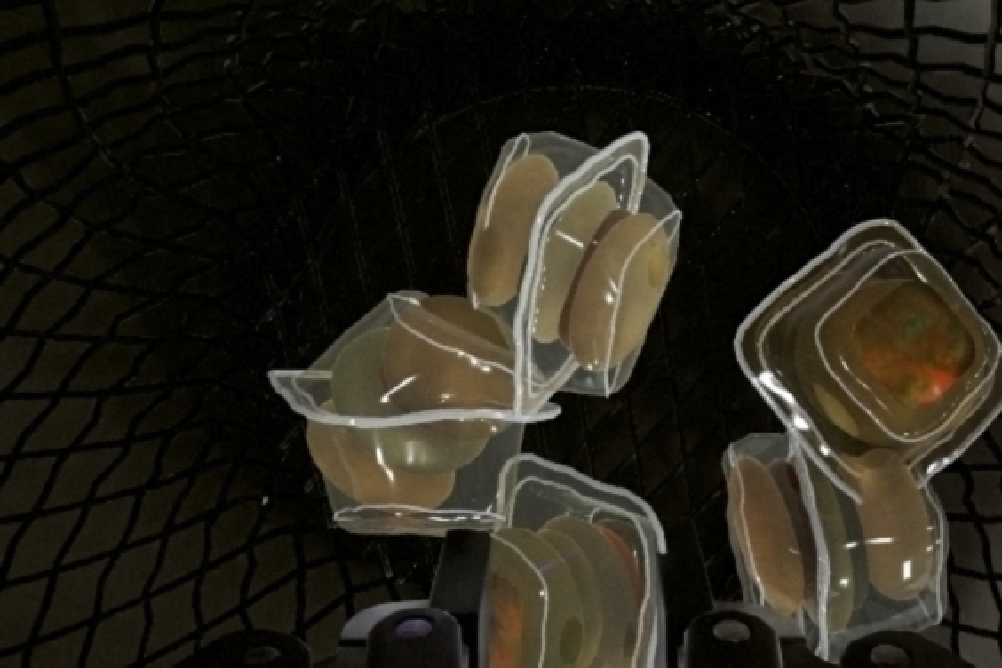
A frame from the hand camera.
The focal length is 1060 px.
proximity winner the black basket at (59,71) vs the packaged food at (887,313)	black basket
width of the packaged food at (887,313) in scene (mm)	34
